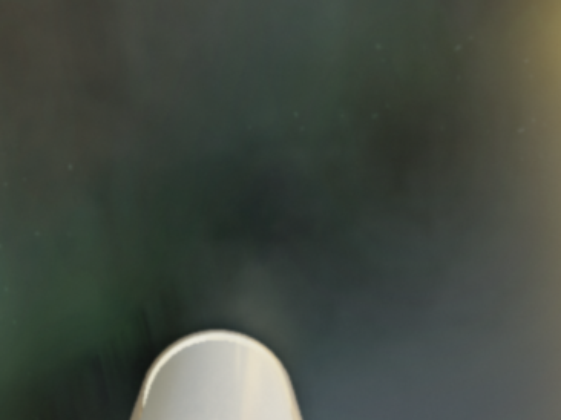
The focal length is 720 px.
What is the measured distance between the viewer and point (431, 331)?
209 mm

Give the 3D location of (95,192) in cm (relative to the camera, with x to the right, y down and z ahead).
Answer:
(-5.2, -0.5, 19.8)

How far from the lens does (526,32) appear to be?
8.04 inches

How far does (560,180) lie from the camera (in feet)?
0.68

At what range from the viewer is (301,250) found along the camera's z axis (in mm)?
204

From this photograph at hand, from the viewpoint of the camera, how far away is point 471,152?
0.674ft

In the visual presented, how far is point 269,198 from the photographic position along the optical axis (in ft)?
0.66

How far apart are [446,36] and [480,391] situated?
101 mm

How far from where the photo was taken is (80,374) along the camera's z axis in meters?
0.20

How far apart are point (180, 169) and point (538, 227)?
0.10 meters

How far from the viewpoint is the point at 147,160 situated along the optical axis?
7.81 inches

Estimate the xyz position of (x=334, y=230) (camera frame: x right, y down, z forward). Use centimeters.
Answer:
(1.5, 0.6, 20.4)

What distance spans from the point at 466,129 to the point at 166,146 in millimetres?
83

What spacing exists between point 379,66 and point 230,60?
0.04 m

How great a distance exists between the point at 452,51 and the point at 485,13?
13mm

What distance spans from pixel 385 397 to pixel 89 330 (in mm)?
87

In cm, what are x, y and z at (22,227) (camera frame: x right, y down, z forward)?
(-7.3, 0.5, 19.7)

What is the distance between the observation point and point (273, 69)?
0.20 meters
